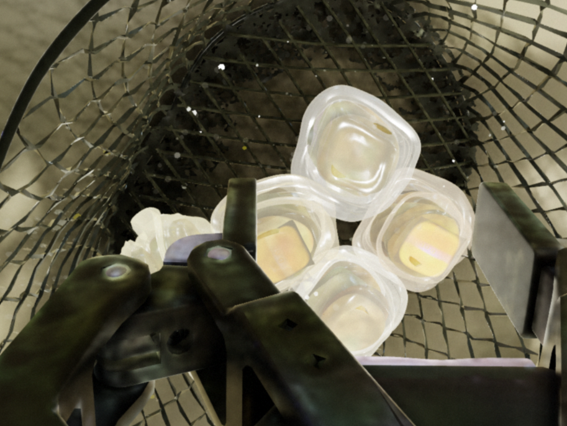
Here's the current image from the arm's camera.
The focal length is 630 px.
The packaged snack at pixel x=350, y=178 — how wide is it in reality (meters)? A rough figure will do. Answer in a sentence. Answer: The span of the packaged snack at pixel x=350, y=178 from edge to edge is 0.04 metres.
Depth reading at the packaged snack at pixel x=350, y=178 (meters)? A rough figure will do. Answer in a sentence. Answer: Measured from the camera, the packaged snack at pixel x=350, y=178 is 0.21 metres away.
